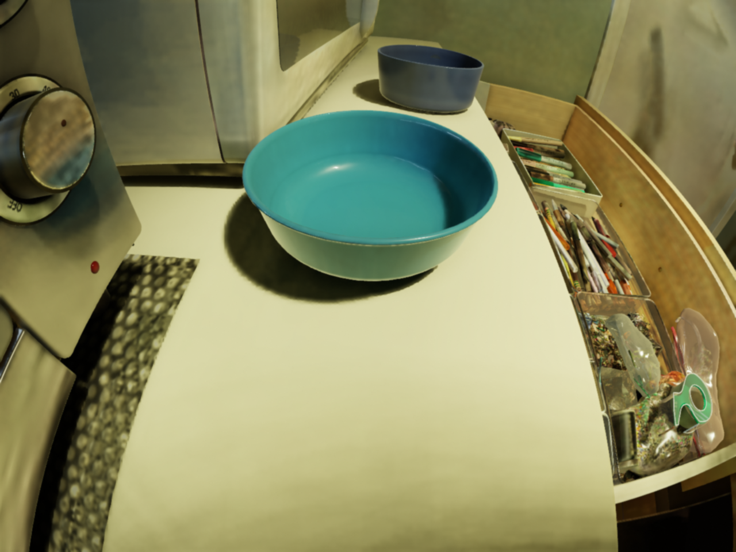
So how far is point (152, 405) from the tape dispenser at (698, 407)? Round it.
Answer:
The 3D distance between point (152, 405) and the tape dispenser at (698, 407) comes to 0.47 m.
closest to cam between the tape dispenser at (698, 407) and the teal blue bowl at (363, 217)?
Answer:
Of the two, the tape dispenser at (698, 407) and the teal blue bowl at (363, 217), the one nearest the camera is the teal blue bowl.
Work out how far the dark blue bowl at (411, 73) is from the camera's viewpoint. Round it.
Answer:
The z-distance from the camera to the dark blue bowl at (411, 73) is 0.26 m.
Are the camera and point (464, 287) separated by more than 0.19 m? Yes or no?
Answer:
no
